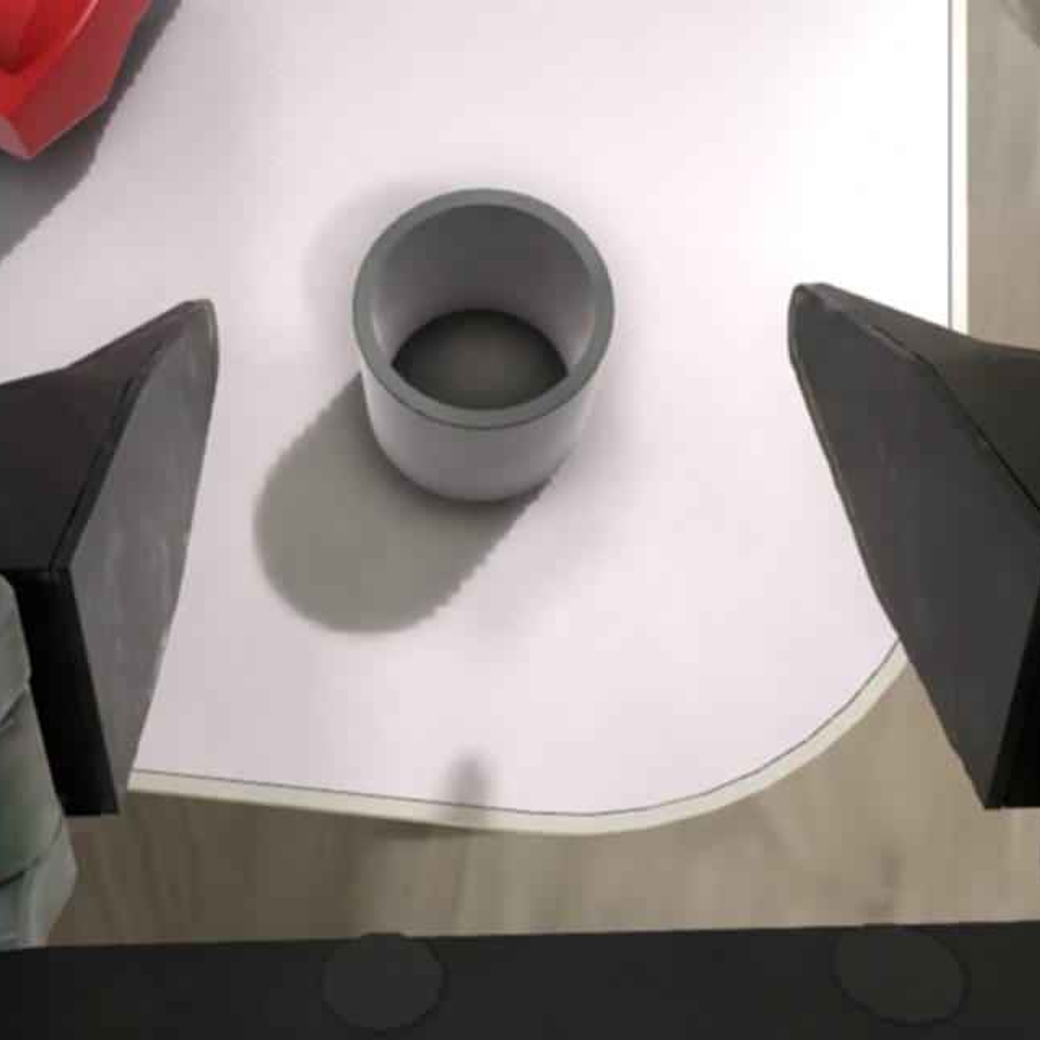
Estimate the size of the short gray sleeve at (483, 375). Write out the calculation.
True size ≈ 4.4 cm
Edges: (483, 188), (483, 500)
Size in the image = 500 - 188 = 312 px
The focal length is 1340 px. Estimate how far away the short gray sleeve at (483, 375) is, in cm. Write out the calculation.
Depth = focal length × true size / size in the image = 1340 × 4.4 / 312 = 18.9 cm
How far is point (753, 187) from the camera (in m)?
0.208
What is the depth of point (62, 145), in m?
0.216
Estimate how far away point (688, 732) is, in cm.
18.7
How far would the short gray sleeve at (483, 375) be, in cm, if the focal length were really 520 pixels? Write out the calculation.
Depth = focal length × true size / size in the image = 520 × 4.4 / 312 = 7.3 cm
